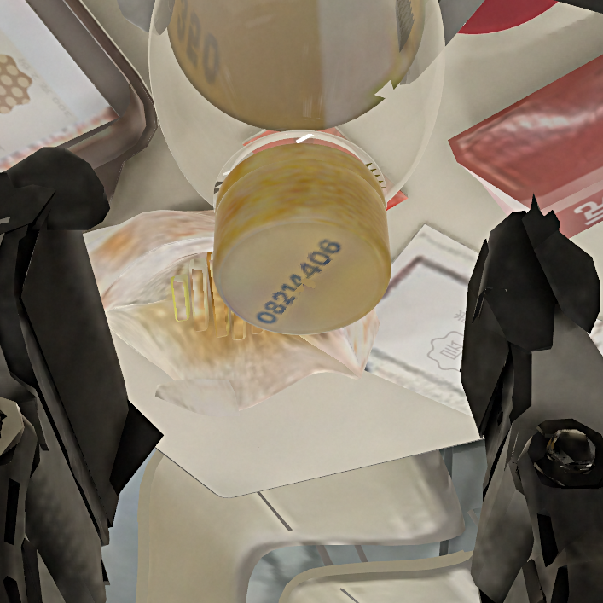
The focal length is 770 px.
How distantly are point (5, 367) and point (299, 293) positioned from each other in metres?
0.05

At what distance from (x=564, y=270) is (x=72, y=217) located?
0.218 ft

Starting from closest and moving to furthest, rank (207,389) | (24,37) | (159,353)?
(24,37) → (207,389) → (159,353)

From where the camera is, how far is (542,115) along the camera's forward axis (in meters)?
0.35

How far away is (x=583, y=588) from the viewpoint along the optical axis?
67 millimetres

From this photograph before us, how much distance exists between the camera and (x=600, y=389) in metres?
0.10

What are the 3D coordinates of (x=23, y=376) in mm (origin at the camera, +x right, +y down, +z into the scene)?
(-31, 8, 86)

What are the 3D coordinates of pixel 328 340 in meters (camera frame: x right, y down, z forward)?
(0.015, 0.021, 0.416)

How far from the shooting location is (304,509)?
137.5 centimetres

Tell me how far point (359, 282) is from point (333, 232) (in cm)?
1.2

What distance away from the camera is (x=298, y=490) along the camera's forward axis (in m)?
1.32

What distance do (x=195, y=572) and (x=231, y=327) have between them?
986 mm

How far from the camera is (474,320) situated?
0.385ft

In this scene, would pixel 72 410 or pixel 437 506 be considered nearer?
pixel 72 410

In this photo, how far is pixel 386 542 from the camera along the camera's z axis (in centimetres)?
144.5

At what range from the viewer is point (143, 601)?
1102mm

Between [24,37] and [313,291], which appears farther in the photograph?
[24,37]
